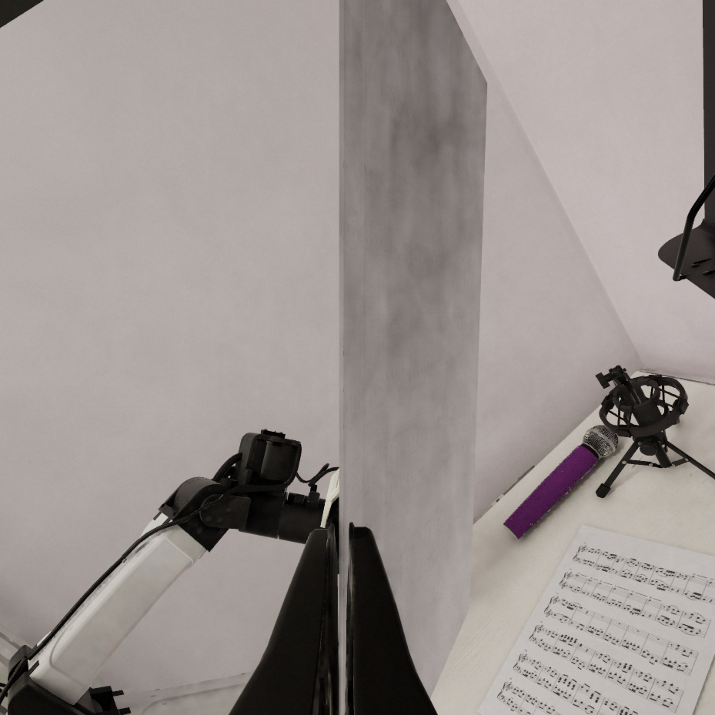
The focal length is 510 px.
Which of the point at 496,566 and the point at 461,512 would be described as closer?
the point at 461,512

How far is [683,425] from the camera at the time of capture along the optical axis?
0.797 metres

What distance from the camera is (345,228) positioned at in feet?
0.378

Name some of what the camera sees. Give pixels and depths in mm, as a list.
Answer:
- purple glitter microphone [595, 442]: 821 mm
- sheet music page [633, 636]: 591 mm
- black microphone tripod stand [653, 442]: 712 mm

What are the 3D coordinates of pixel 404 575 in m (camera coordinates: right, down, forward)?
(0.018, 0.081, 0.190)

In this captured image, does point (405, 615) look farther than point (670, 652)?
No

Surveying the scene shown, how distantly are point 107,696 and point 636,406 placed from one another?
0.666 meters

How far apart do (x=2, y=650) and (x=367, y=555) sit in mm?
845

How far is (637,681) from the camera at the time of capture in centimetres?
55.1

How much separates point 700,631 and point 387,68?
666mm

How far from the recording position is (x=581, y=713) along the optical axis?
0.557 meters

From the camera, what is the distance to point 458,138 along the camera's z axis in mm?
228

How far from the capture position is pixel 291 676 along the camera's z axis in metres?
0.068

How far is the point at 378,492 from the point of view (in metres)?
0.158

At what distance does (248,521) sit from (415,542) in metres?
0.450

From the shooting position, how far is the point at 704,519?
655 millimetres

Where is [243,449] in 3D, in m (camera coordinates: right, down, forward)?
(-0.140, 0.112, 0.628)

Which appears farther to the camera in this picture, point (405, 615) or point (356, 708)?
point (405, 615)
